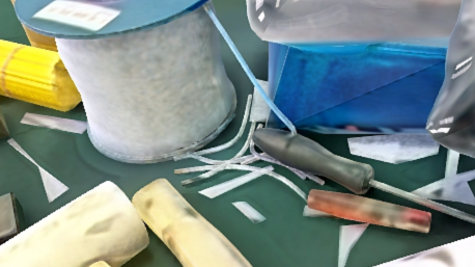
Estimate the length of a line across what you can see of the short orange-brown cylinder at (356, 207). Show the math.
Physical size: about 8.5 cm
Opposite edges: (308, 199), (430, 221)
Size in pixels = sqrt((430 - 308)^2 + (221 - 199)^2) = 124 px
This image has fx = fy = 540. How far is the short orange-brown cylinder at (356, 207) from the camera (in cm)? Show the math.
Distance = focal length * physical size / size in pixels = 540 * 8.5 / 124 = 37.0 cm
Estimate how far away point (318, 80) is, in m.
0.42
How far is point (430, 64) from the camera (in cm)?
36.2
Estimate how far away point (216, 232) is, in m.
0.35
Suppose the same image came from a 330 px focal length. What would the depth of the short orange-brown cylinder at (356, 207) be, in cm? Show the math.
Distance = focal length * physical size / size in pixels = 330 * 8.5 / 124 = 22.6 cm
